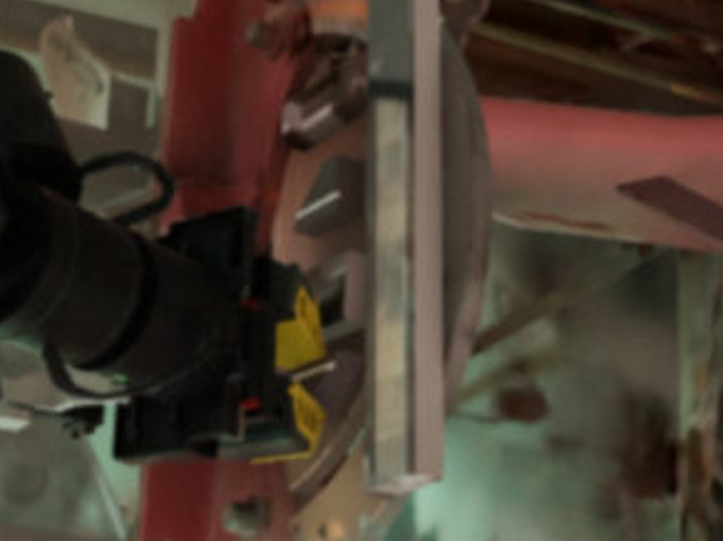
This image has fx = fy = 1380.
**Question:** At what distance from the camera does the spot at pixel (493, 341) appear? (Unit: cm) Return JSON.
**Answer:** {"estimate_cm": 130.4}

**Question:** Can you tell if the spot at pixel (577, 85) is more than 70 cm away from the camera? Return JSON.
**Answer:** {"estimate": true}

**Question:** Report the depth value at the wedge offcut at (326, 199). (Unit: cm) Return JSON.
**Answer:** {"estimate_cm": 66.5}

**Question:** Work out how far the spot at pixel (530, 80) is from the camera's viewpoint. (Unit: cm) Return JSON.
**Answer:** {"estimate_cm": 139.9}

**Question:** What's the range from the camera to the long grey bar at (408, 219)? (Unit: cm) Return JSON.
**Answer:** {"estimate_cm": 60.7}

